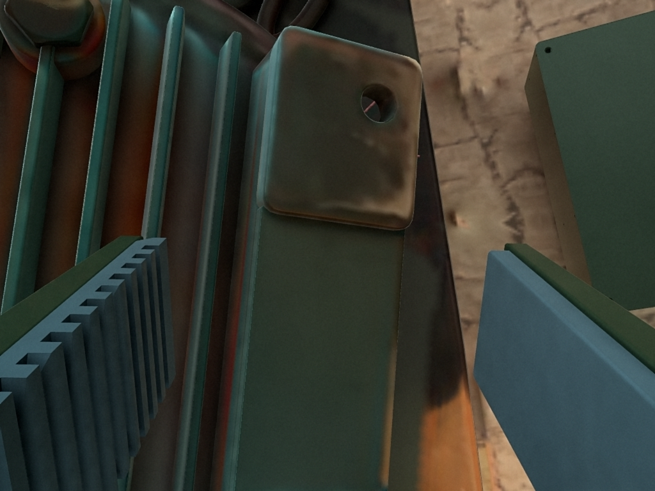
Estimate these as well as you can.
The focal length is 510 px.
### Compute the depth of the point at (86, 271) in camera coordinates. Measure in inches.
That's 2.5 inches.

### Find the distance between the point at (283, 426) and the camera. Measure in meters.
About 0.136 meters.

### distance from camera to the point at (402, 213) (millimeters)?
That's 149 millimeters.

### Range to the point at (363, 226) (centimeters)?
The camera is 14.8 centimeters from the point at (363, 226).

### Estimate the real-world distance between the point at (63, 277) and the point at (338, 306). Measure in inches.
3.6 inches or so.

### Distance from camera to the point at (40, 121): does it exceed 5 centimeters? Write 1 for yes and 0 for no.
1

